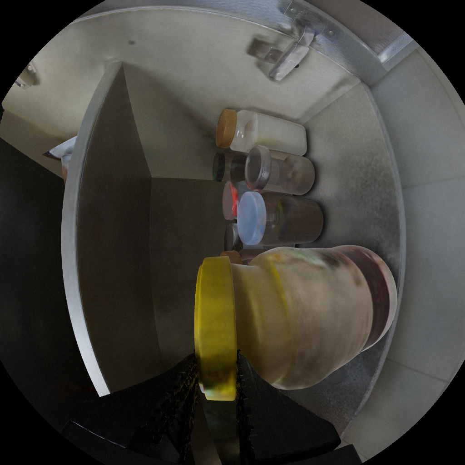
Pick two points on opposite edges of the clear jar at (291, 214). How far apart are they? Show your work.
True size ≈ 6.6 cm
Edge pixels: (290, 244), (292, 195)
Apparent size = √((292 − 290)² + (244 − 195)²) = 49 px
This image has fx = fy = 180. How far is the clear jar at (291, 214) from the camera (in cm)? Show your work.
Depth = focal length × true size / apparent size = 180 × 6.6 / 49 = 24.2 cm
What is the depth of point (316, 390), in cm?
20.6
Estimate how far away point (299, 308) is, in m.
0.095
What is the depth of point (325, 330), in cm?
8.5
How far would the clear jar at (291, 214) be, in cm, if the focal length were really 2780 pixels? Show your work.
Depth = focal length × true size / apparent size = 2780 × 6.6 / 49 = 374.4 cm
